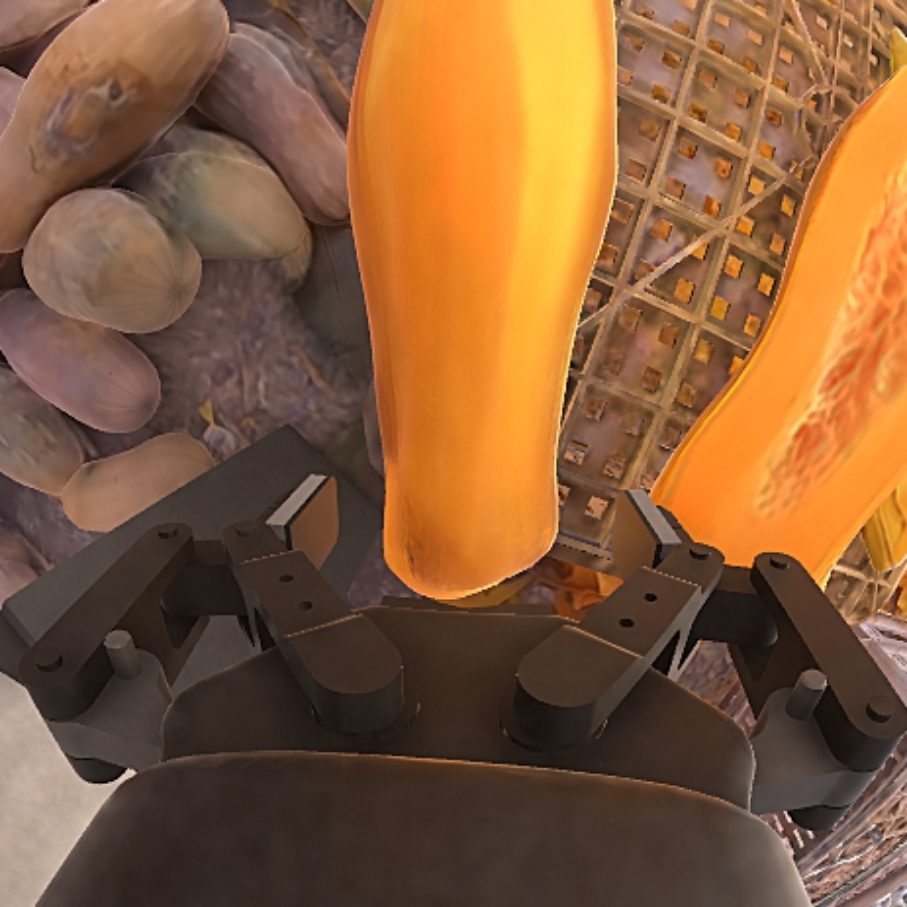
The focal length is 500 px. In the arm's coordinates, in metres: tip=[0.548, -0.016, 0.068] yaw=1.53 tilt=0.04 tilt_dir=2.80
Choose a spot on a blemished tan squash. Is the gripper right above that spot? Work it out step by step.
Blemished tan squash: at (128, 91)
Going straight down, the gripper lands at: (476, 495)
Error right in the picture ≈ -0.281 m
Error up in the picture ≈ 0.242 m
Picture right, in the arm's axes = (cos(yaw), sin(yaw)) = (cos(1.53), sin(1.53)) = (0.041, 0.999)
Picture up, in the arm's axes = (-sin(yaw), cos(yaw)) = (-0.999, 0.041)
Move = error right × picture right + error up × picture up = -0.281 × (0.041, 0.999) + 0.242 × (-0.999, 0.041) = (-0.253, -0.271) m
Goal = tip + move = (0.548, -0.016) + (-0.253, -0.271) = (0.295, -0.287) m
Distance to move = √((-0.253)² + (-0.271)²) = 0.371 m
Lined up (within 0.02 m)? 0.371 ≥ 0.02, so no
